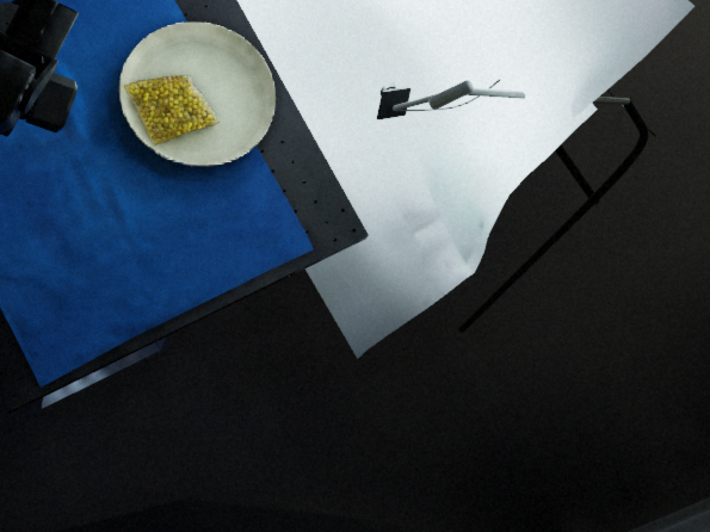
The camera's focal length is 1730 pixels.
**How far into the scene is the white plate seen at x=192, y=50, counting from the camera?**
2.24 m.

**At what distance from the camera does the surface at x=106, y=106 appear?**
2.20 m.

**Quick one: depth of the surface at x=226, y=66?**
2.25 m.

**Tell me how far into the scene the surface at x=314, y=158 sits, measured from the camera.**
2.24 m.

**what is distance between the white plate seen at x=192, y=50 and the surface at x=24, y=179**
0.28 m.

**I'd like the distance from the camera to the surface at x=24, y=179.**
2.15 m.

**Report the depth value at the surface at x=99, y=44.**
2.22 m.

